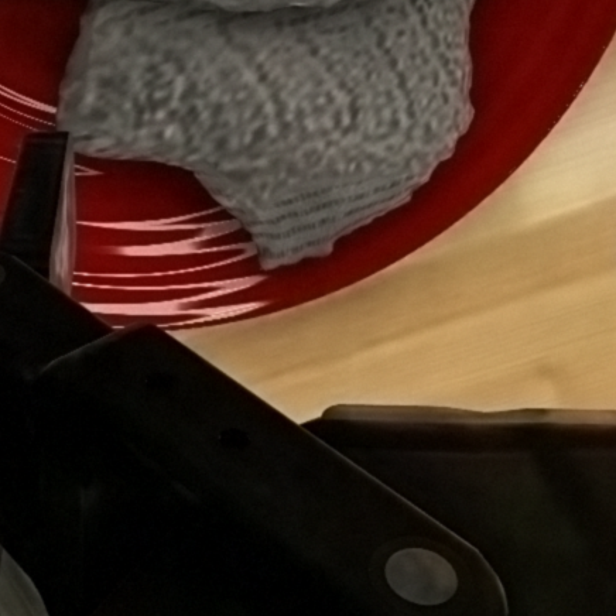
**Question:** Judge whether the spot at (250,308) lies more than 70 centimeters away from the camera.
**Answer:** nope

**Question:** Estimate how far from the lens the spot at (585,68) is. Use cm. Digits only.
**Answer:** 27.8

**Question:** From this vantage point, how far off is the spot at (247,546) (cm)? Digits only.
**Answer:** 7.7

**Question:** When you look at this photo, can you tell me which of the two, the spot at (481,368) or the spot at (256,64), is positioned farther away from the camera that took it?
**Answer:** spot at (481,368)

**Question:** what is distance of the spot at (522,262) to the camera
Use cm. Digits only.
**Answer:** 33.9

**Question:** In three-dimensional space, how far apart are the spot at (522,262) and the spot at (256,64) (cm)? Digits only.
**Answer:** 12.8

**Question:** How far is the spot at (250,308) from the spot at (585,68) (cm)? Digits only.
**Answer:** 11.3

**Question:** Estimate how far from the lens the spot at (105,437) is. Use cm. Digits only.
**Answer:** 8.6

